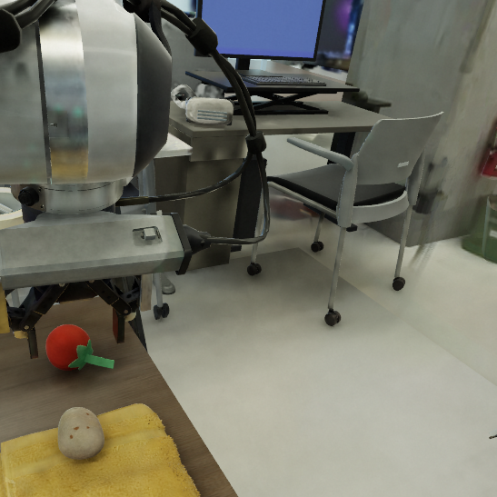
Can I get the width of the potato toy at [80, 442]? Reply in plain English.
About 4.0cm.
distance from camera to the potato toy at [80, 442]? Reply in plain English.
The potato toy at [80, 442] sits about 43.2cm away.
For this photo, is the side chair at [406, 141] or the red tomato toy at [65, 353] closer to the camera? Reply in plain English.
Going with the red tomato toy.
